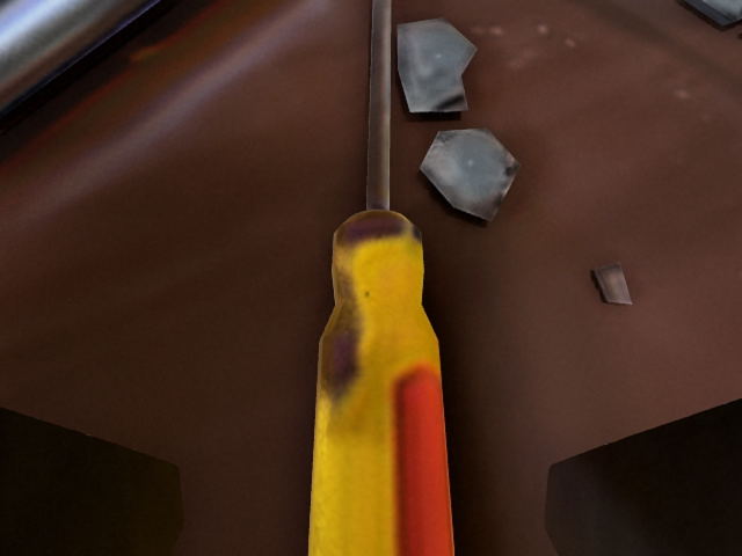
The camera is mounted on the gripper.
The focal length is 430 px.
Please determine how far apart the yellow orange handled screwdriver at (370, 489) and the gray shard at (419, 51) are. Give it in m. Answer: Approximately 0.123 m.
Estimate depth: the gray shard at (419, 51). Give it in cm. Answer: Estimated at 13.3 cm.
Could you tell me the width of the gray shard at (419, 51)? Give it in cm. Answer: The gray shard at (419, 51): about 2.2 cm.
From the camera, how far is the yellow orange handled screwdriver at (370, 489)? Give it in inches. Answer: Somewhere near 3.1 in.
